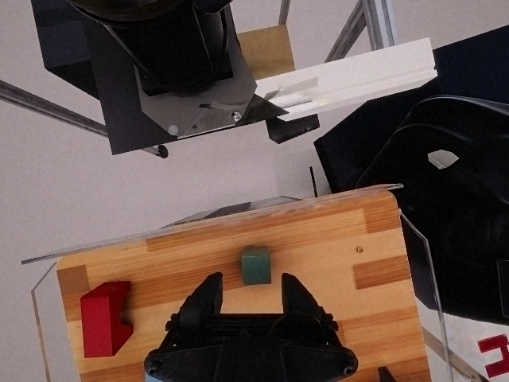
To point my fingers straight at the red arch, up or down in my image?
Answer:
down
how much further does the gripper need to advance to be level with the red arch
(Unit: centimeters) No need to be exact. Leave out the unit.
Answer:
2
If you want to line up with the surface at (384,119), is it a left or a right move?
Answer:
right
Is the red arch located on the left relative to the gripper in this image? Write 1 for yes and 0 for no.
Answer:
1
